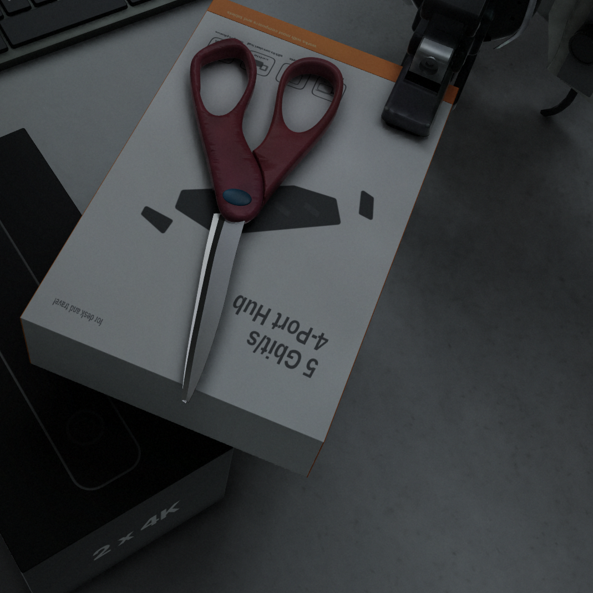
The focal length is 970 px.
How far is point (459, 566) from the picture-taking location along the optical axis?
488 millimetres

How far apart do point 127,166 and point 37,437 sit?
122 mm

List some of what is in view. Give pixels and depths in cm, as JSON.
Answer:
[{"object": "red scissors", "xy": [237, 173], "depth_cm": 40.5}]

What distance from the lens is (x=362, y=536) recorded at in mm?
489

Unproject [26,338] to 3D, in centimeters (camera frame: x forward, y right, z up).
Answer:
(38.5, -10.7, -1.7)

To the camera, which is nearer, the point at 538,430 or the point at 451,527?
the point at 451,527

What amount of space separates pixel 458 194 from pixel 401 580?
0.239m

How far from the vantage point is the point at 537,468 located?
0.518 meters

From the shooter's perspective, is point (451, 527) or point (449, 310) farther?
point (449, 310)

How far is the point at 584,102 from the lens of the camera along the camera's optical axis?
25.49 inches

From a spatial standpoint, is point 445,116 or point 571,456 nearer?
point 445,116

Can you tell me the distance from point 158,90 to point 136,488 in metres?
0.174

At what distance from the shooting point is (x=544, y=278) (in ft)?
1.892

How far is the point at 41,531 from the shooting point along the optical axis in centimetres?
39.6

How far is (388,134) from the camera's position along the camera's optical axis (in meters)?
0.438

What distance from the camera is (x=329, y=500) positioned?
49.6 centimetres

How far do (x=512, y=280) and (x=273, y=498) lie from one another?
0.196 metres

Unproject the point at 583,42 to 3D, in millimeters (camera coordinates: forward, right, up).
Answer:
(550, 163, 144)
